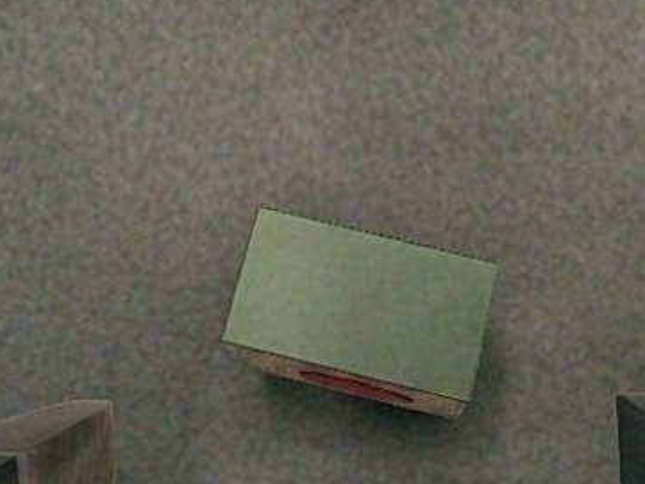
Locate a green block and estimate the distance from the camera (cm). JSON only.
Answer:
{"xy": [304, 325], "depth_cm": 15.8}

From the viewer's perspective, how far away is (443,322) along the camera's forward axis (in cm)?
15.7

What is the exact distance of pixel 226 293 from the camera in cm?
19.8

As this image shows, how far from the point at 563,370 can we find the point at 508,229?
0.087ft

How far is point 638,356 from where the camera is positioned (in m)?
0.19

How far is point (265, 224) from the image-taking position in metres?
0.16

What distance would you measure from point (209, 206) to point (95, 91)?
0.03 m

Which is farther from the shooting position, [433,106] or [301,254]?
[433,106]

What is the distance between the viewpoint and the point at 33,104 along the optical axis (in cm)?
20.9

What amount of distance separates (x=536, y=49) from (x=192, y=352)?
83mm

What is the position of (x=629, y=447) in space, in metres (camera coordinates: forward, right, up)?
(0.134, 0.037, -0.025)

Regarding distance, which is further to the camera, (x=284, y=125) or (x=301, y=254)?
(x=284, y=125)

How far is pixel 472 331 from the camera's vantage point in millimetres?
156

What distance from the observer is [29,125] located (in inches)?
8.19

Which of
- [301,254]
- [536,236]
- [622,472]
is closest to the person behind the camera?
[622,472]

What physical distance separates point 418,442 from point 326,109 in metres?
0.06

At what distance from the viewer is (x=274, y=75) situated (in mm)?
207

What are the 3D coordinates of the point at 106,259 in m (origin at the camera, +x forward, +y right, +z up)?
(0.201, -0.038, -0.003)
